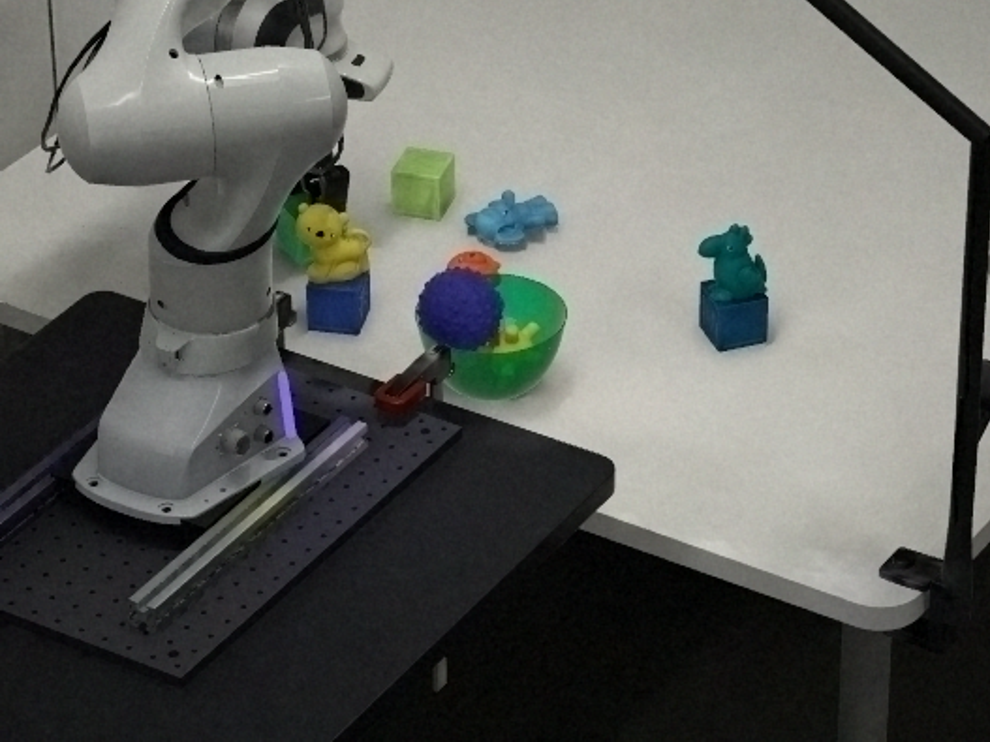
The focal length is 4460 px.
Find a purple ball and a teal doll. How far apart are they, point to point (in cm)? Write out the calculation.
Purple ball: pixel (478, 305), depth ≈ 437.3 cm
Teal doll: pixel (748, 273), depth ≈ 446.7 cm
Gap across the image ≈ 27.0 cm
Depth gap = 446.7 − 437.3 = 9.4 cm
Total distance = √(gap across the image² + depth gap²) = √(27.0² + 9.4²) = 28.6 cm
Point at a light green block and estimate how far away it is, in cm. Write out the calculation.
Pixel: (419, 198)
Edge pixels: (418, 217), (428, 150)
Size in the image = √((428 − 418)² + (217 − 150)²) = 68 px
Physical size ≈ 7.3 cm
Distance = focal length × physical size / size in the image = 4460 × 7.3 / 68 = 478.8 cm
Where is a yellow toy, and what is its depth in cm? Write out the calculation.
Pixel: (340, 263)
Edge pixels: (334, 210), (334, 281)
Size in the image = 281 − 210 = 71 px
Physical size ≈ 7.5 cm
Distance = focal length × physical size / size in the image = 4460 × 7.5 / 71 = 471.1 cm
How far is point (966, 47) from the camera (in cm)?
504.6
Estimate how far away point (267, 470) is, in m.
4.037
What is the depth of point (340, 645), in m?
3.894
